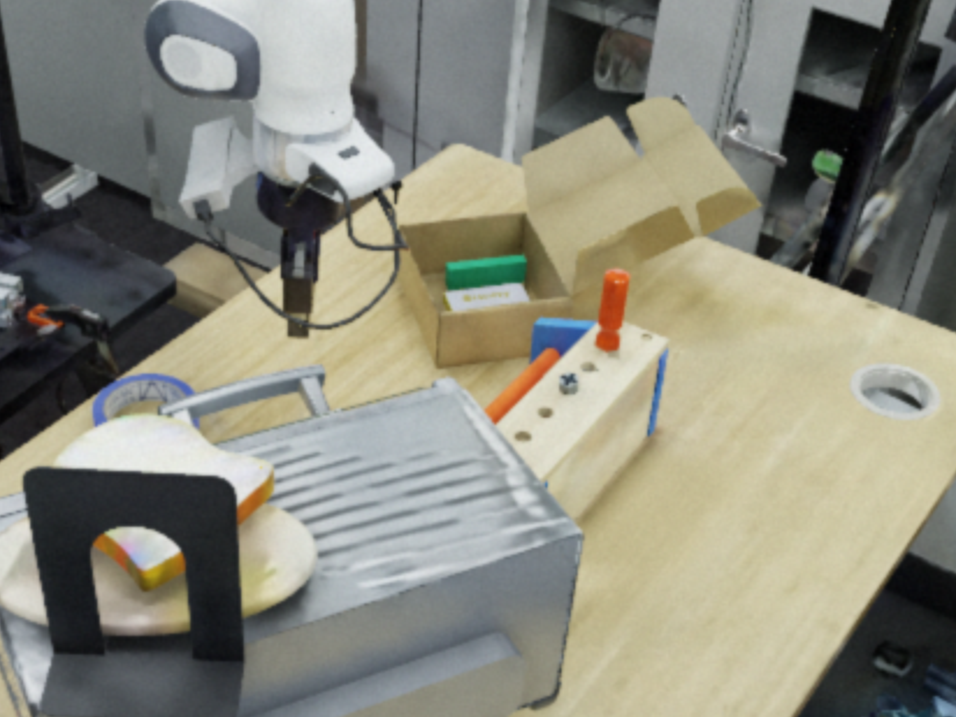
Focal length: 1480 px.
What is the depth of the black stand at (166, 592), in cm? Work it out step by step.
Actual size ≈ 11.9 cm
Opposite edges: (44, 599), (241, 589)
Apparent size = sqrt((241 - 44)^2 + (599 - 589)^2) = 197 px
Distance = focal length * actual size / apparent size = 1480 * 11.9 / 197 = 89.4 cm
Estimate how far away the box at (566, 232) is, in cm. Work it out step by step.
Actual size ≈ 37.9 cm
Opposite edges: (415, 319), (716, 148)
Apparent size = sqrt((716 - 415)^2 + (319 - 148)^2) = 346 px
Distance = focal length * actual size / apparent size = 1480 * 37.9 / 346 = 162.1 cm
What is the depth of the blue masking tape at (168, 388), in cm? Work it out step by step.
Actual size ≈ 8.9 cm
Opposite edges: (93, 407), (178, 379)
Apparent size = sqrt((178 - 93)^2 + (407 - 379)^2) = 89 px
Distance = focal length * actual size / apparent size = 1480 * 8.9 / 89 = 148.0 cm
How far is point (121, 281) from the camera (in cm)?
179.8
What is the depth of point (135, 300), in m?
1.772
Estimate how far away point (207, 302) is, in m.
2.919
